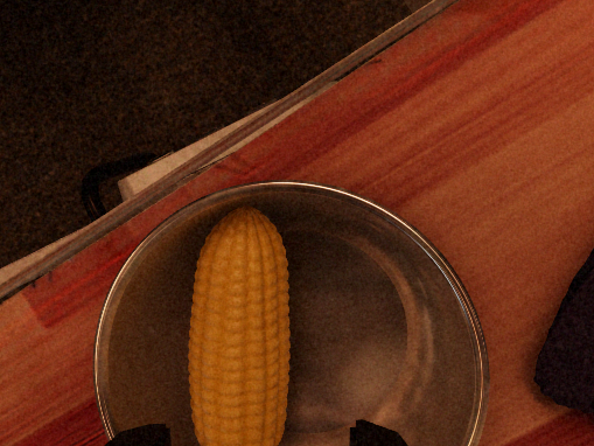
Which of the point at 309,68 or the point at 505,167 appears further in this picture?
the point at 309,68

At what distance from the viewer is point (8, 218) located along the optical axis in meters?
0.850

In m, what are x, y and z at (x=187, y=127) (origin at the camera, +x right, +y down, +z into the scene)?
(-0.107, -0.092, 0.814)

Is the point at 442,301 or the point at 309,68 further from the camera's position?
the point at 309,68

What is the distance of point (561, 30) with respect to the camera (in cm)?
26.4

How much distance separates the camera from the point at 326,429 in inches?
11.56

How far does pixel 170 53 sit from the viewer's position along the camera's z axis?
0.803m

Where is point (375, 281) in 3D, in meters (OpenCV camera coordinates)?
(0.026, 0.020, 0.283)

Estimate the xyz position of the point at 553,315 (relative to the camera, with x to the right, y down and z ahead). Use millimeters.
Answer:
(85, 31, 279)

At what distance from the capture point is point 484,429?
0.289 metres

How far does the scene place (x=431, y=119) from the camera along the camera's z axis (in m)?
0.273

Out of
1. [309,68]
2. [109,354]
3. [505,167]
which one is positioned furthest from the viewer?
[309,68]

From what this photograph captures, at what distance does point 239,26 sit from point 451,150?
1.814 ft

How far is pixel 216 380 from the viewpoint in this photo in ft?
0.853

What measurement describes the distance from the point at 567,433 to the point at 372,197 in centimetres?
10.5

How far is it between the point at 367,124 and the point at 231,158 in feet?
0.153

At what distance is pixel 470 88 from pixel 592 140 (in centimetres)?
4.2

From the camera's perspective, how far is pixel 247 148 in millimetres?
281

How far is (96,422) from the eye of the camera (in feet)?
0.998

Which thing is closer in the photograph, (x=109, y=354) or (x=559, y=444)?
(x=109, y=354)

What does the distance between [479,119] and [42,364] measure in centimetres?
17.6

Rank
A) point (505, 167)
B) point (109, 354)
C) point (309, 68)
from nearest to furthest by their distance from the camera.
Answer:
point (109, 354) < point (505, 167) < point (309, 68)

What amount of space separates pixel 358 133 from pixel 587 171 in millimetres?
74
